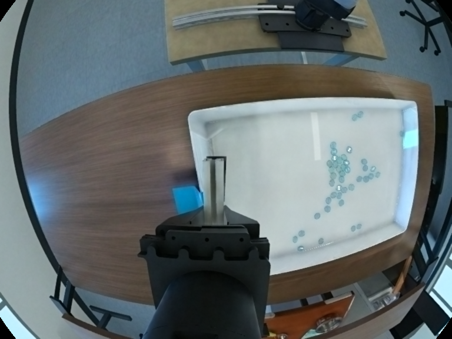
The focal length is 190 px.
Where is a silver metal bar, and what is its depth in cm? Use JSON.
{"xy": [210, 193], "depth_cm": 17.6}
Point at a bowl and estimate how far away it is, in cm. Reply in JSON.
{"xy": [327, 323], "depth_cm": 42.9}
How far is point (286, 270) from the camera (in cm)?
25.5
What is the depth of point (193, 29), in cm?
28.2
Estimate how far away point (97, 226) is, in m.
0.287
